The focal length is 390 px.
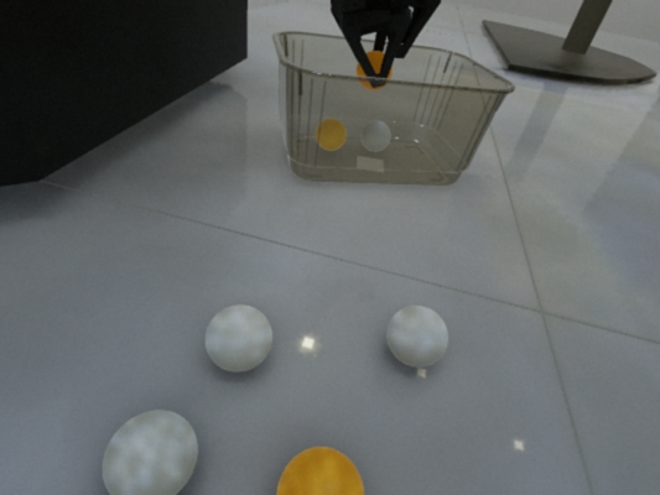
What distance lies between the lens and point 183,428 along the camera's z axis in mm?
181

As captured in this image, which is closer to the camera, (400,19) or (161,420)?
(161,420)

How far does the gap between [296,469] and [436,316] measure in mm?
130

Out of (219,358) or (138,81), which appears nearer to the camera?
(219,358)

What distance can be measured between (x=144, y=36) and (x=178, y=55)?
0.242 ft

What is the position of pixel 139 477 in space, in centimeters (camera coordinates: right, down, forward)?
(-8.0, 9.7, 16.2)

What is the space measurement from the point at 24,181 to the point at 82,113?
0.079 meters

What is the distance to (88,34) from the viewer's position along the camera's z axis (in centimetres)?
32.9

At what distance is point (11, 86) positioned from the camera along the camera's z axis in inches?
10.74

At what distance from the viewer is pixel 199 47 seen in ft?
1.702

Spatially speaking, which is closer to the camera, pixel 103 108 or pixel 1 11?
pixel 1 11

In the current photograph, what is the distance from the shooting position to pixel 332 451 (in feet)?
0.596

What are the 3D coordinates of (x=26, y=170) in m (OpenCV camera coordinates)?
(-0.239, -0.061, 0.304)

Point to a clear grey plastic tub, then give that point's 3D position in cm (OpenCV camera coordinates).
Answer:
[411,133], at (8.7, -12.2, 41.1)

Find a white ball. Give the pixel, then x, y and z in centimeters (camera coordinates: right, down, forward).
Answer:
[411, 343], at (5.2, 6.1, 24.3)

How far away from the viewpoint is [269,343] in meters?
0.236

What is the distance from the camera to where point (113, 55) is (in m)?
0.364

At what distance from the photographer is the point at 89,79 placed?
13.46 inches

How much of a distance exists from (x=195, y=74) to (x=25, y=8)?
0.262 metres
